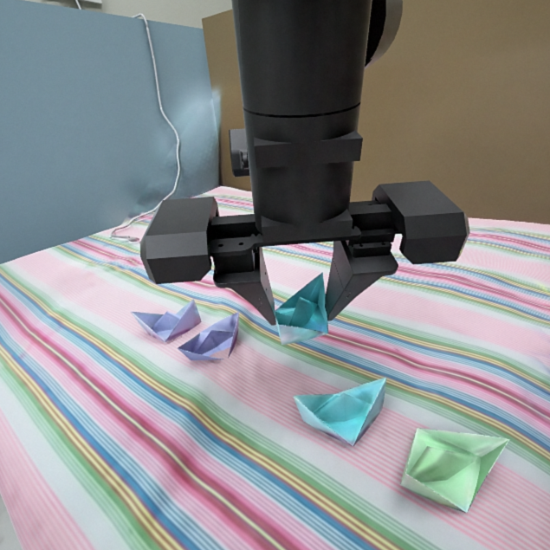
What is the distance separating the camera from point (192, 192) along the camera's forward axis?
92.3cm

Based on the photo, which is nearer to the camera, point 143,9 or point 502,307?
point 502,307

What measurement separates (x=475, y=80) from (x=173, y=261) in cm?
63.4

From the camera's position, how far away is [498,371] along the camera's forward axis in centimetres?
26.5

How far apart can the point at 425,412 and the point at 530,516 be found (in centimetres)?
7.3

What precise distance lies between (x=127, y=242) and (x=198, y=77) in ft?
1.74

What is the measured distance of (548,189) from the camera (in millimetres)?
539

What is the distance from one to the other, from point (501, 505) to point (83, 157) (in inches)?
32.79

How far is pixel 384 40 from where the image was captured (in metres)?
0.17

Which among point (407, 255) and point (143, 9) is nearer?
point (407, 255)

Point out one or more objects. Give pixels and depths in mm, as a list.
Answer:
- lavender paper boat (218,339): 309 mm
- teal paper boat (306,314): 248 mm
- green paper boat (446,469): 192 mm

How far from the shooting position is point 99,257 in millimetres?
560

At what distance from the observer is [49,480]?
218 mm

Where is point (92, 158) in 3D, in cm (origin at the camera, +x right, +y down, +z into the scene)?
(-40.4, -25.8, 68.8)

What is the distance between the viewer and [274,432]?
8.87 inches

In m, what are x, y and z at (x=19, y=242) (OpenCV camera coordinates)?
(-0.510, -0.066, 0.621)

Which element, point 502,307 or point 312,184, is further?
point 502,307

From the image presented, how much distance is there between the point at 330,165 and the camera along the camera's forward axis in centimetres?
14.7
